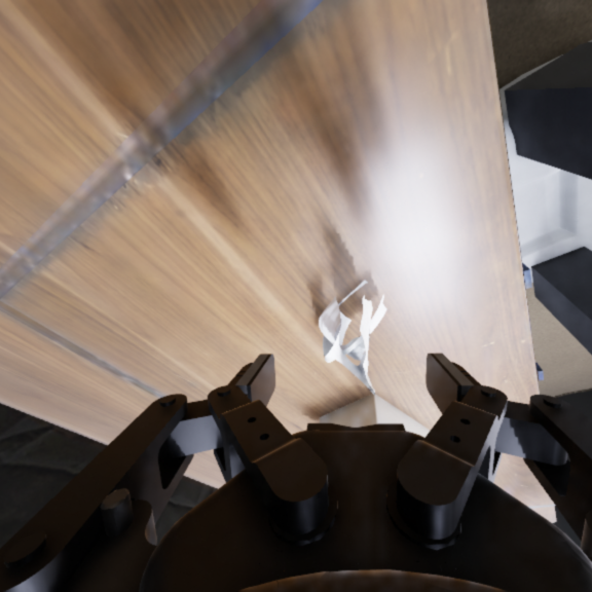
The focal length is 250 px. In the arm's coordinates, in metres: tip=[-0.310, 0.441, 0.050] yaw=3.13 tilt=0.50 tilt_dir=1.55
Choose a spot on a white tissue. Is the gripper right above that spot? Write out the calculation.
White tissue: pixel (333, 321)
Spot straight below the gripper: (346, 269)
Error right in the image ≈ -0.011 m
Error up in the image ≈ -0.023 m
Image right, in the arm's axes = (cos(yaw), sin(yaw)) = (cos(3.13), sin(3.13)) = (-1.000, 0.012)
Image up, in the arm's axes = (-sin(yaw), cos(yaw)) = (-0.012, -1.000)
Move = error right · image right + error up · image up = -0.011 · (-1.000, 0.012) + (-0.023) · (-0.012, -1.000) = (0.011, 0.023) m
Target = tip + move = (-0.310, 0.441) + (0.011, 0.023) = (-0.299, 0.464) m
Distance to move = √(0.011² + 0.023²) = 0.025 m
Lined up (within 0.02 m)? 0.025 ≥ 0.02, so no
